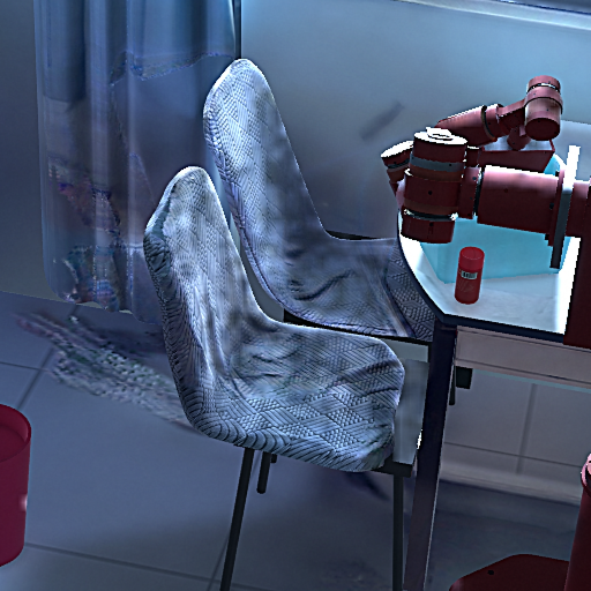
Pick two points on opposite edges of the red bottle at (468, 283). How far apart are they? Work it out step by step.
Physical size: about 4.6 cm
Edge pixels: (455, 282), (480, 285)
Apparent size = sqrt((480 - 455)^2 + (285 - 282)^2) = 25 px
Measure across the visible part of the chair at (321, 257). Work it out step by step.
Physical size: about 63.0 cm
Edge pixels: (203, 111), (388, 339)
Apparent size = sqrt((388 - 203)^2 + (339 - 111)^2) = 294 px
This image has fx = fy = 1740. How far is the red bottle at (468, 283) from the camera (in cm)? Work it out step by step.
Depth = focal length * physical size / apparent size = 1740 * 4.6 / 25 = 320.2 cm
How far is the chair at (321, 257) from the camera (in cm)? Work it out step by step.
Depth = focal length * physical size / apparent size = 1740 * 63.0 / 294 = 372.9 cm
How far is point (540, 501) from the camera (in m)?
4.018
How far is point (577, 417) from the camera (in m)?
4.282
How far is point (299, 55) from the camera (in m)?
4.019
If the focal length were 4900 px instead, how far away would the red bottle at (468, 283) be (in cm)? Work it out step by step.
Depth = focal length * physical size / apparent size = 4900 * 4.6 / 25 = 901.6 cm
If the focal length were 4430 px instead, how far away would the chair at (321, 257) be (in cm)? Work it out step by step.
Depth = focal length * physical size / apparent size = 4430 * 63.0 / 294 = 949.3 cm
